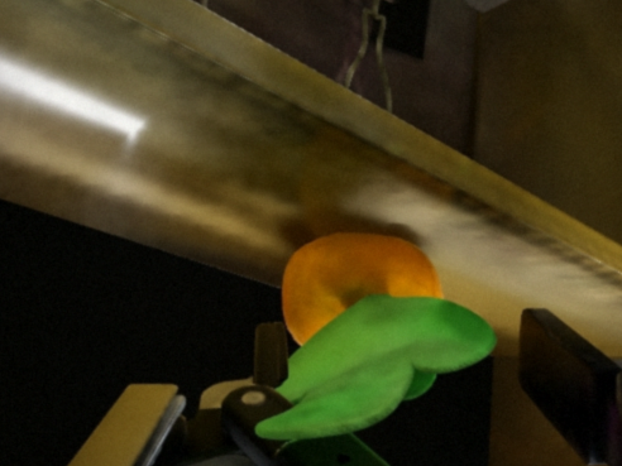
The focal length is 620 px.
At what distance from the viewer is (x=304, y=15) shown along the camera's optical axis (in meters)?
0.340

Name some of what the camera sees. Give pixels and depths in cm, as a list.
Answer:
- hanging utensil (204, 4): 22.5 cm
- carrot plush toy (352, 299): 15.8 cm

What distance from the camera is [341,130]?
12.3 centimetres

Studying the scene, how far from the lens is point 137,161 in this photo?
0.507 feet

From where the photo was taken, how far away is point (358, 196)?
6.13 inches

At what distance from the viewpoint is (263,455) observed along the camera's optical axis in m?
0.101

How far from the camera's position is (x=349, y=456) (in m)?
0.091

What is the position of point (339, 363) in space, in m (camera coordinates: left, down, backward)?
(-0.006, 0.026, -0.123)

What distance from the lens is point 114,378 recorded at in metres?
0.219

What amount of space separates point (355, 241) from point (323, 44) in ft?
0.687

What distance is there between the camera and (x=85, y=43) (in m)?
0.106

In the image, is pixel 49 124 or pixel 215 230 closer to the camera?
pixel 49 124

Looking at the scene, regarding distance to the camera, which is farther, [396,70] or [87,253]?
[396,70]

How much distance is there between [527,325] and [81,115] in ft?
0.390

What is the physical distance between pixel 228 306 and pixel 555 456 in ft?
0.601

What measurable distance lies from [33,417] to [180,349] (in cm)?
5.6

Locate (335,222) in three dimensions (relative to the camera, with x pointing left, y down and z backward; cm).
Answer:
(-0.7, -0.3, -17.8)
